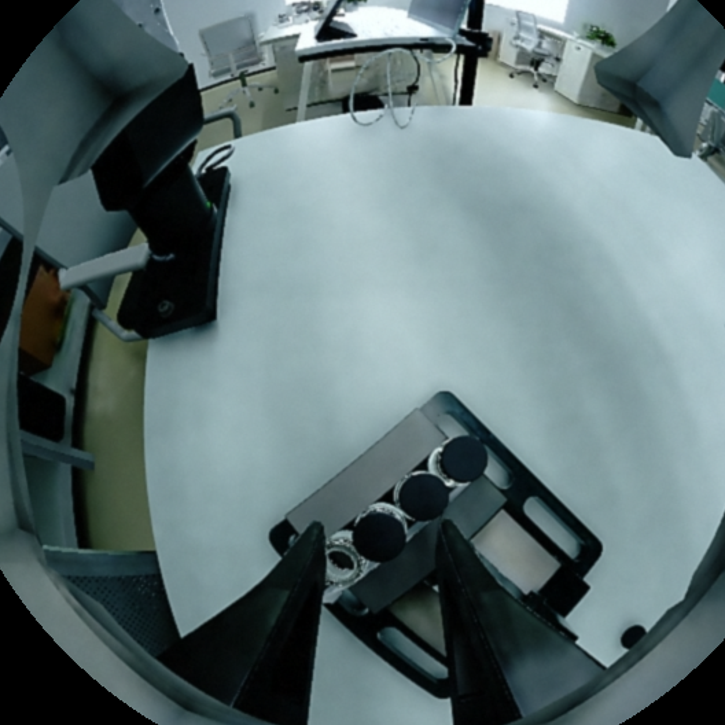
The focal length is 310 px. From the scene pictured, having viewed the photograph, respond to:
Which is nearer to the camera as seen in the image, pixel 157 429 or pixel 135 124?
pixel 135 124

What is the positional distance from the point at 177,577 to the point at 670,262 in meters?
0.525

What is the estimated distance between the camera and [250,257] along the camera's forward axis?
0.240m

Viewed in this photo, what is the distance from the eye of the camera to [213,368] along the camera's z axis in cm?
20.3

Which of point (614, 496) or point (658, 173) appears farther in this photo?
point (658, 173)

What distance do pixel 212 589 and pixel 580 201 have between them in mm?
468

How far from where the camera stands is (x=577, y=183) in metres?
0.261

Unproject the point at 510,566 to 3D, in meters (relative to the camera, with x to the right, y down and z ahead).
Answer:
(0.069, 0.103, 0.120)

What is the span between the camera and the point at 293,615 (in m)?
0.054

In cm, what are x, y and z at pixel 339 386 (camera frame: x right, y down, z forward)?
(-1.4, 1.5, 19.2)

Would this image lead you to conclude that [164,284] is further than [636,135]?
No

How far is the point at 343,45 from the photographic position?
0.284 metres

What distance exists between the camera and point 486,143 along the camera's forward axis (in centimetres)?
29.4

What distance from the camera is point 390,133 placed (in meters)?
0.309

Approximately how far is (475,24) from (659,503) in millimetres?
717

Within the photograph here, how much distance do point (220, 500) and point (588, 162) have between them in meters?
0.540

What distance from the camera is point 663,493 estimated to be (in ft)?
0.447
